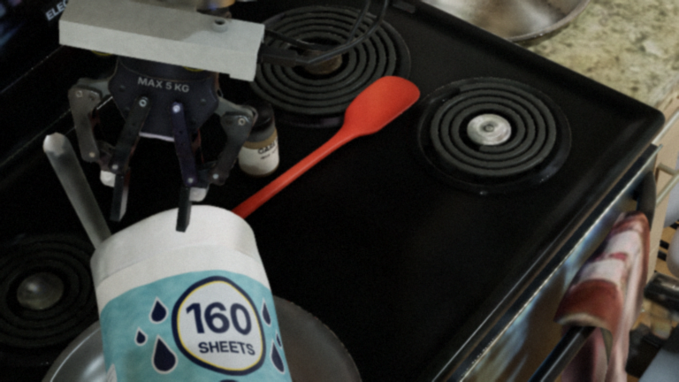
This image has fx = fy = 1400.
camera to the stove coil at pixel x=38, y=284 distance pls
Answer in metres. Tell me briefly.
Roughly 1.45 m from the viewpoint.
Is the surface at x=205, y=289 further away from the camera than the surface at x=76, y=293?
no
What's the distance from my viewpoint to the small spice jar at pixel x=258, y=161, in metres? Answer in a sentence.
I'd say 1.52 m.
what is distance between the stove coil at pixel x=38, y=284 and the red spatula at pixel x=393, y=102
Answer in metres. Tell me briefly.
About 0.45 m.
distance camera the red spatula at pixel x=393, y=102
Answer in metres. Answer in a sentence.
I'd say 1.60 m.
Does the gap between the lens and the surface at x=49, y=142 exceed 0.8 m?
yes
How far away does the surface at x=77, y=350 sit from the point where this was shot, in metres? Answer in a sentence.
The depth is 1.34 m.
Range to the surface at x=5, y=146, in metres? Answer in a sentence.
The depth is 1.55 m.
